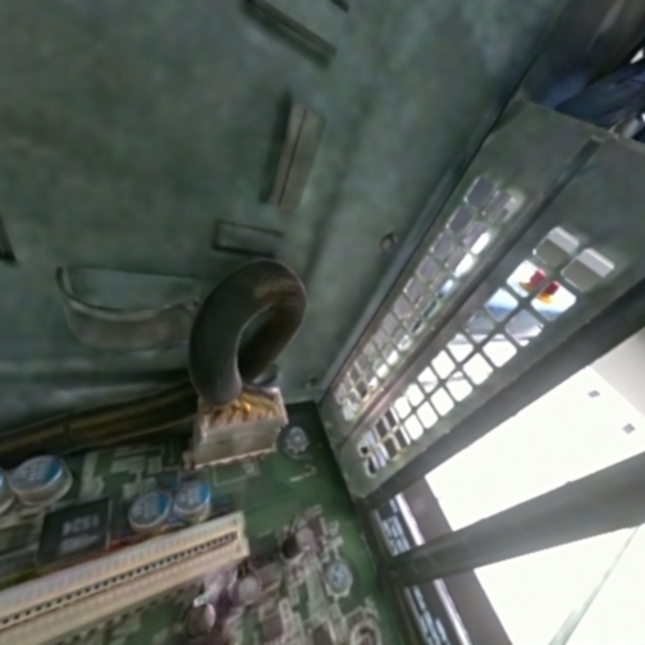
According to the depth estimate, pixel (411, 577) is 2.8 inches from the camera.
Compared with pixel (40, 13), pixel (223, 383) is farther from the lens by 0.8 inches.
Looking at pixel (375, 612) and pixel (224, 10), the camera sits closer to pixel (224, 10).
